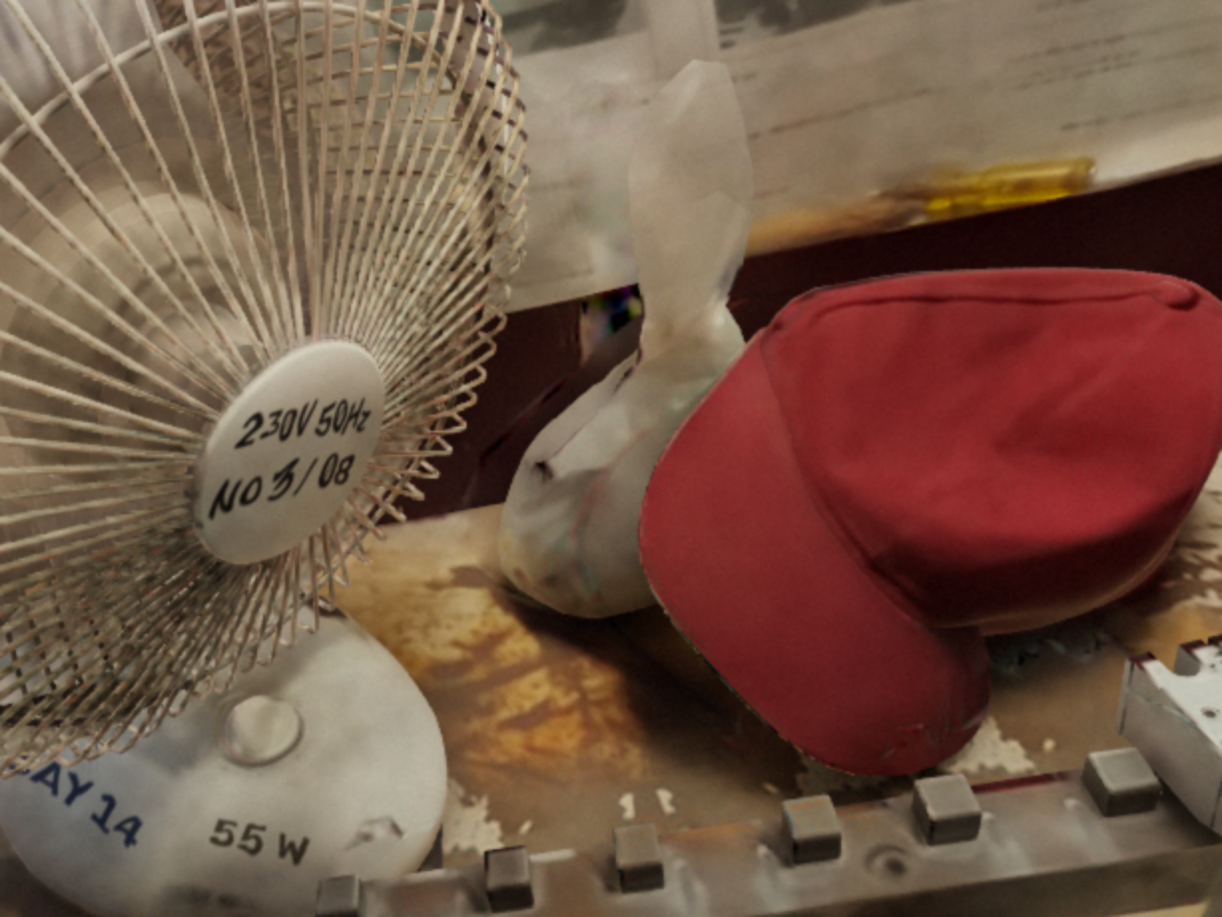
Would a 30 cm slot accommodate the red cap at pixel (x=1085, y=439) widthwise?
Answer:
yes
